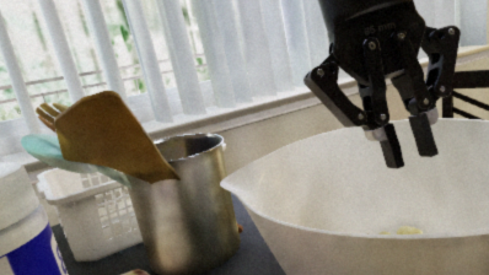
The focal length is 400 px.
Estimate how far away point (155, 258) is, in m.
0.513
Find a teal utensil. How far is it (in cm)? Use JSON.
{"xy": [37, 145], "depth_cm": 40.2}
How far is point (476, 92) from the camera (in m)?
1.558
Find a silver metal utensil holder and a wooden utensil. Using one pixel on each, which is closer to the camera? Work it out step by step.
Silver metal utensil holder: pixel (192, 210), depth ≈ 48.5 cm
Wooden utensil: pixel (100, 135), depth ≈ 39.6 cm
Comparison: 39.6 < 48.5
Answer: wooden utensil
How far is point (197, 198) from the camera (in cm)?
48.5
